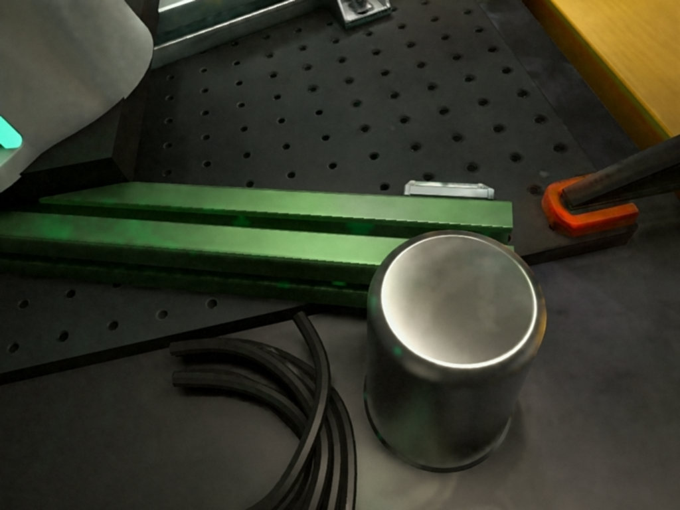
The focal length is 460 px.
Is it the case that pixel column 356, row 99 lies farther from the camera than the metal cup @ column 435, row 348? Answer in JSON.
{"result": true}
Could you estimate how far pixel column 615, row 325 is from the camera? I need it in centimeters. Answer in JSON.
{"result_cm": 21.5}
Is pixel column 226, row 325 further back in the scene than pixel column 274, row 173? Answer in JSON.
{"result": false}
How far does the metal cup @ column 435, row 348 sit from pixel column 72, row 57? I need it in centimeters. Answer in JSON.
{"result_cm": 21.6}
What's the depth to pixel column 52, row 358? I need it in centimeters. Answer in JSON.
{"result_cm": 22.5}
